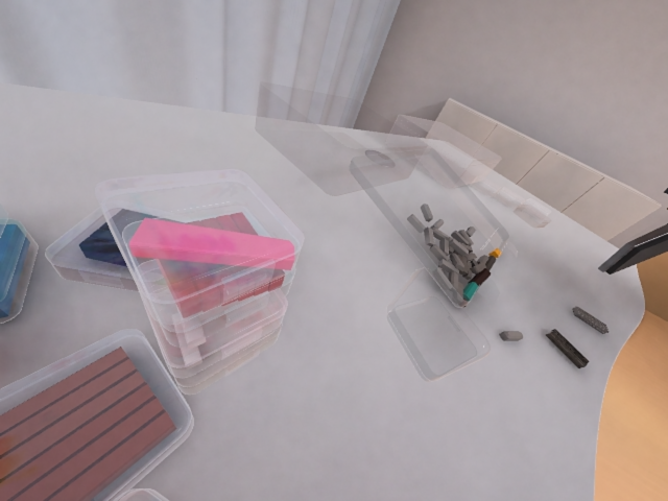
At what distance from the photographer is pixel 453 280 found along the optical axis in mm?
223

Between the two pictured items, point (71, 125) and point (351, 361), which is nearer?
point (351, 361)

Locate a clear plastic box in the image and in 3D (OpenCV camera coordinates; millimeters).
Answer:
(358, 157), at (27, -101, 250)

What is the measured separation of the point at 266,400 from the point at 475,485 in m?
0.121

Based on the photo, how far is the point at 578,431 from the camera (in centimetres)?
16.9

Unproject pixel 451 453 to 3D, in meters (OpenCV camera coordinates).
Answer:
(0.067, 0.115, 0.131)

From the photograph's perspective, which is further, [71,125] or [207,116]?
[207,116]

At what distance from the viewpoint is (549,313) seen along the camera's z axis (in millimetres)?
265

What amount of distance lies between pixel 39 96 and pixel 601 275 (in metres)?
0.808

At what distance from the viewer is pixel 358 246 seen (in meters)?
0.232

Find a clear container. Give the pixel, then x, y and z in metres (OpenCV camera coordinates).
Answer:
(416,325), at (0.051, 0.045, 0.141)

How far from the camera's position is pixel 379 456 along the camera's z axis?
119 mm

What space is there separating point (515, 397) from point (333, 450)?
147 mm

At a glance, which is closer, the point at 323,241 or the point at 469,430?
the point at 469,430

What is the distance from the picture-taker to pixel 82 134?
0.694ft

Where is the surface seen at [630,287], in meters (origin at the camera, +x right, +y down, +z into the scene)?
(0.530, 0.066, 0.412)

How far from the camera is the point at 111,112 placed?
9.85 inches

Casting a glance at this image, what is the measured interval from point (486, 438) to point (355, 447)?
89mm

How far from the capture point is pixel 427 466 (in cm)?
12.3
